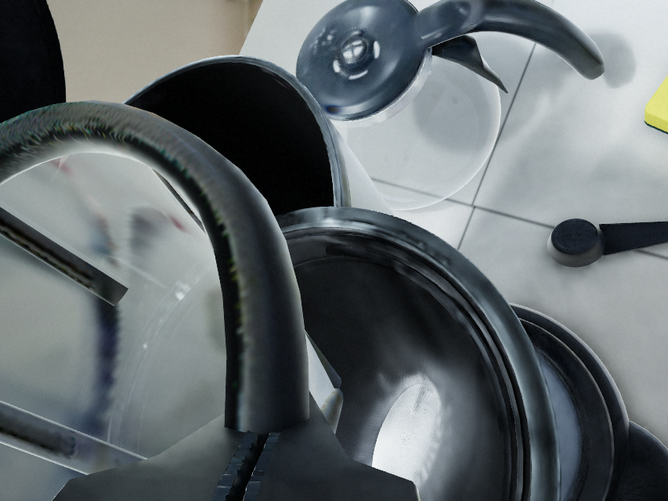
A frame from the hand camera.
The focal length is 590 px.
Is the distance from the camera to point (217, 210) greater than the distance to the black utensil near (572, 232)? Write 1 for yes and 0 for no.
0
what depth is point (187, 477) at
about 1.9 inches
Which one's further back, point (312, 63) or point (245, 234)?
point (312, 63)
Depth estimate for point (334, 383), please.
about 6.4 inches
